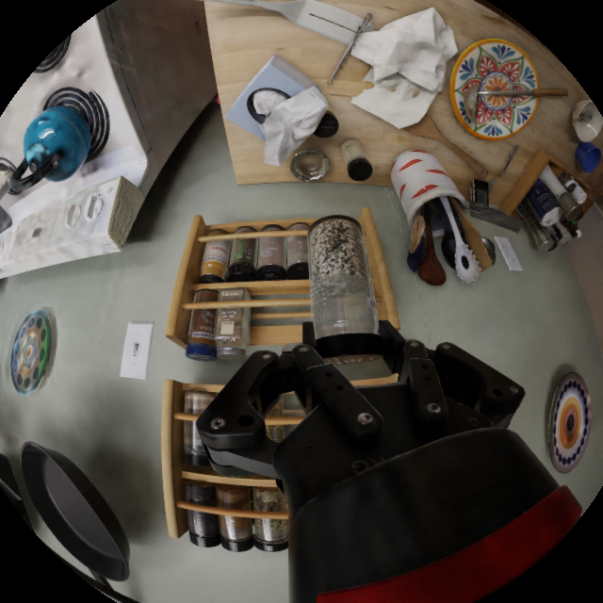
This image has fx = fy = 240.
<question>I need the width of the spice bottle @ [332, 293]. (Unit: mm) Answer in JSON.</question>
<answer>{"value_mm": 44}</answer>
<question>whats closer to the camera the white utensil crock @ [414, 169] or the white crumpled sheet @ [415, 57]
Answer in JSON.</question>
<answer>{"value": "white crumpled sheet"}</answer>
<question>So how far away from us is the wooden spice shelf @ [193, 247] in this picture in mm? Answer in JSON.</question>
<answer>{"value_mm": 373}</answer>
